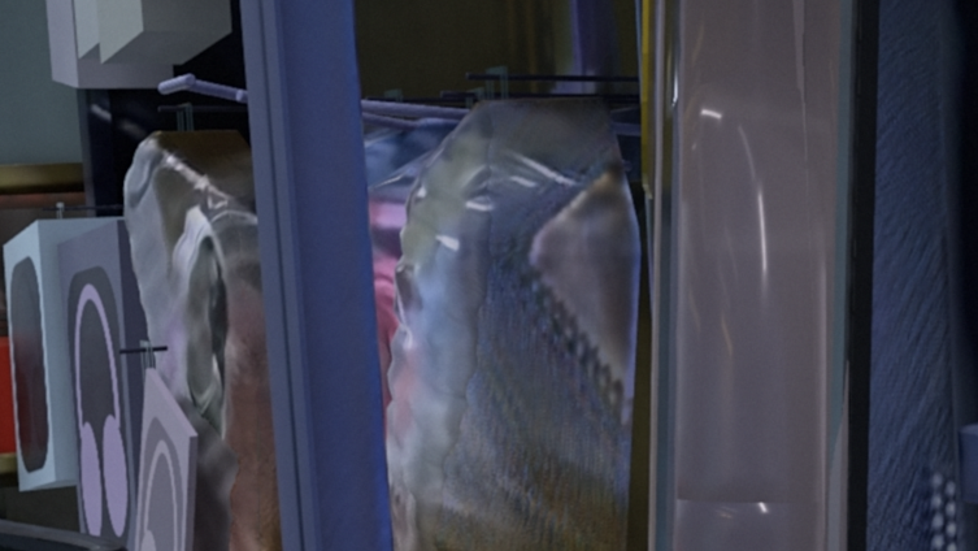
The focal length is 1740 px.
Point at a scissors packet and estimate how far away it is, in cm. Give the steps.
Position in the image: (752, 208)
Endpoints: (650, 404), (869, 408)
Apparent size = √((869 - 650)² + (408 - 404)²) = 219 px
Physical size ≈ 1.2 cm
Depth = focal length × physical size / apparent size = 1740 × 1.2 / 219 = 9.5 cm
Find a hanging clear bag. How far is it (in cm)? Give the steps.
Position in the image: (525, 464)
Endpoints: (396, 331), (636, 343)
Apparent size = √((636 - 396)² + (343 - 331)²) = 240 px
Physical size ≈ 10.1 cm
Depth = focal length × physical size / apparent size = 1740 × 10.1 / 240 = 73.2 cm
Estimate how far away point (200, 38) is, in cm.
102.2
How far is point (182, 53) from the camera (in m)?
1.07
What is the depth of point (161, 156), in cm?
87.8
